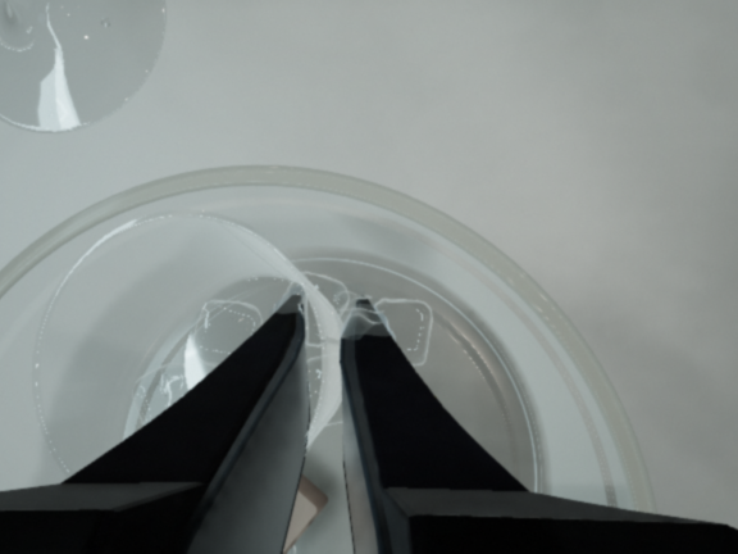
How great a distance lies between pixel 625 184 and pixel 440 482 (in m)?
0.150

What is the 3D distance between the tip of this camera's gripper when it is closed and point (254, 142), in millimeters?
100

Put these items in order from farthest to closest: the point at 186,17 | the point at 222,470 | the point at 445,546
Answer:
the point at 186,17, the point at 222,470, the point at 445,546

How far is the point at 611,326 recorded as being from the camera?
189 mm

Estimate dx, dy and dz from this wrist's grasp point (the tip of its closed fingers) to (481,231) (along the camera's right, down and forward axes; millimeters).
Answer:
(44, -22, 70)

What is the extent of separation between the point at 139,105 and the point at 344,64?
0.230 ft

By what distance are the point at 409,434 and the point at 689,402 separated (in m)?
0.140

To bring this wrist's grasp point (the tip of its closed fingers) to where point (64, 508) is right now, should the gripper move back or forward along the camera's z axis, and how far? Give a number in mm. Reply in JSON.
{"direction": "back", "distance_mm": 75}

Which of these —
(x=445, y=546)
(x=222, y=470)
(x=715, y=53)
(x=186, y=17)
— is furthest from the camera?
(x=186, y=17)

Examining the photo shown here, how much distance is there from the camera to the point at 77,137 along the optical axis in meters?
0.213

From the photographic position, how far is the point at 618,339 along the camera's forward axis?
0.188 m

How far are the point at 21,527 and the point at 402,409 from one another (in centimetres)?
4.7

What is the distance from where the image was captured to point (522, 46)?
19.8 cm

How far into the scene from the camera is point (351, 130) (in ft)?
0.663

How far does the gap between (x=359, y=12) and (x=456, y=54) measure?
0.035 metres

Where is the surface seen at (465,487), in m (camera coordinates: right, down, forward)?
(0.011, 0.023, 0.068)

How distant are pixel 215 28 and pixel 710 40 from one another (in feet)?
0.514

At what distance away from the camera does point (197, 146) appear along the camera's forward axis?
0.681ft

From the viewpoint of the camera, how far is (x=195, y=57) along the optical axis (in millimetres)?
210

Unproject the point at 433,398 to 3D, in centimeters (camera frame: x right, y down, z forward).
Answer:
(0.9, 1.7, 8.6)

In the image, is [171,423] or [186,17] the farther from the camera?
[186,17]

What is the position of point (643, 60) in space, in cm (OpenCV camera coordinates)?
(8.5, -6.6, 19.3)

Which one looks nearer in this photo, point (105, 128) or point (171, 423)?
point (171, 423)

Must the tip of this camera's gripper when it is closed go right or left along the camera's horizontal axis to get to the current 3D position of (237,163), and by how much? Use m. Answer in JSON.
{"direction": "left", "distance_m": 0.034}

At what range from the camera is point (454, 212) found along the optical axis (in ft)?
0.645

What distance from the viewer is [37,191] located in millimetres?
213
